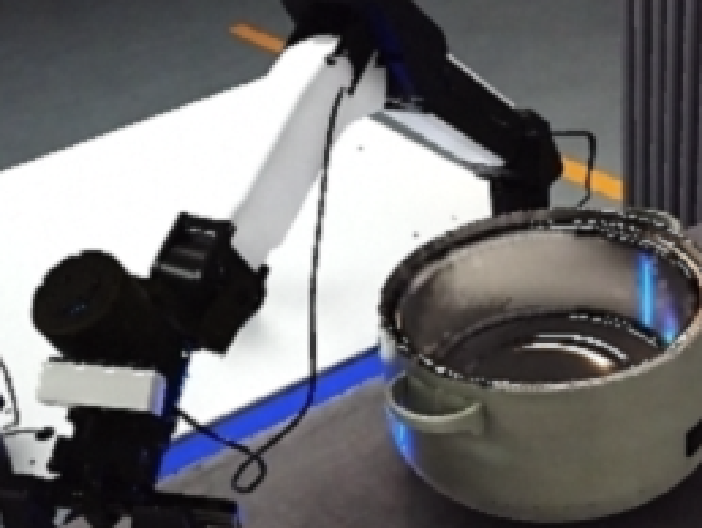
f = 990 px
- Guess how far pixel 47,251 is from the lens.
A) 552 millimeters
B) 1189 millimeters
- B
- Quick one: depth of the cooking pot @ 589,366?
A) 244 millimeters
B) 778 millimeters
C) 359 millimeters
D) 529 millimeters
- B
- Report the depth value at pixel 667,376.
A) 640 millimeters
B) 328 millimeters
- A
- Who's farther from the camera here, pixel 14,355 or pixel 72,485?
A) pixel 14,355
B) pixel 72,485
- A
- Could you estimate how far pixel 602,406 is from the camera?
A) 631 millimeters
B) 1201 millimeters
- A
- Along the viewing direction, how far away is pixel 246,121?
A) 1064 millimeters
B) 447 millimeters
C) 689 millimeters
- C
